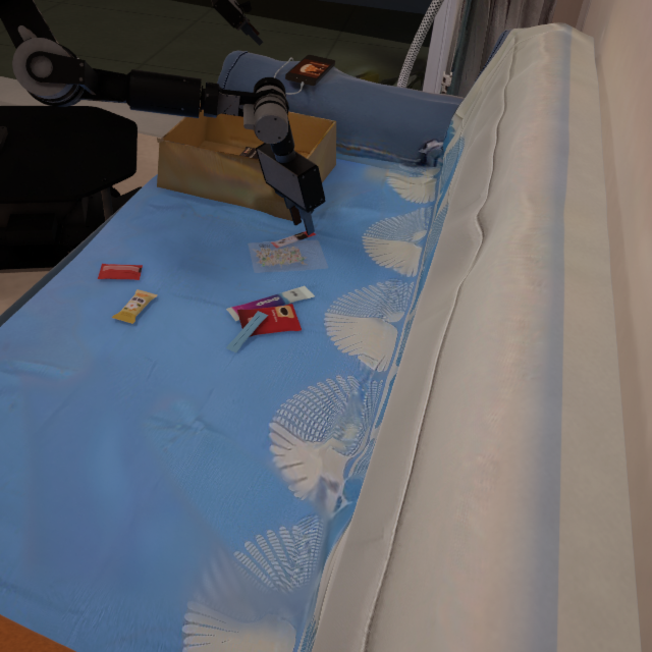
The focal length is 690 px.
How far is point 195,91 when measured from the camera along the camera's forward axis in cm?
109.3

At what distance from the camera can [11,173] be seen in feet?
5.166

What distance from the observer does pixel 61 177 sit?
157.8 centimetres

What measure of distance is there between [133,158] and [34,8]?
688 mm

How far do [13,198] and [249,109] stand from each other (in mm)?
674

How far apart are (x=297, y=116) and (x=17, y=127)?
0.749m

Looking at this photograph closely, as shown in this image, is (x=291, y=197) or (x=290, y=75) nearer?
(x=291, y=197)

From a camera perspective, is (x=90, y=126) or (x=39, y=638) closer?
(x=39, y=638)

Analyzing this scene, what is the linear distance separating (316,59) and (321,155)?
37.6 centimetres

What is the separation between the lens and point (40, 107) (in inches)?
74.06

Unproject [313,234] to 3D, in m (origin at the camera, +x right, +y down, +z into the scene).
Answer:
(-0.026, -0.188, 1.419)

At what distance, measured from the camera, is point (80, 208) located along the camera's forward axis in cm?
175.1

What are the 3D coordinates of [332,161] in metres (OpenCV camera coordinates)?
(0.016, -0.387, 1.619)

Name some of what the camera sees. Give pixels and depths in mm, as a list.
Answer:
- yellow snack packet [140,297]: 1189 mm
- light blue stick sachet [248,329]: 1147 mm
- red printed pouch [287,323]: 1174 mm
- red packet [108,272]: 1249 mm

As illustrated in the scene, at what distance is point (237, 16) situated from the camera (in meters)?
1.968

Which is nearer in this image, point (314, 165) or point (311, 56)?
point (314, 165)

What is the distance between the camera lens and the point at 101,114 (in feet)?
6.156

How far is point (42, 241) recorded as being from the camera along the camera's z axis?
5.539ft
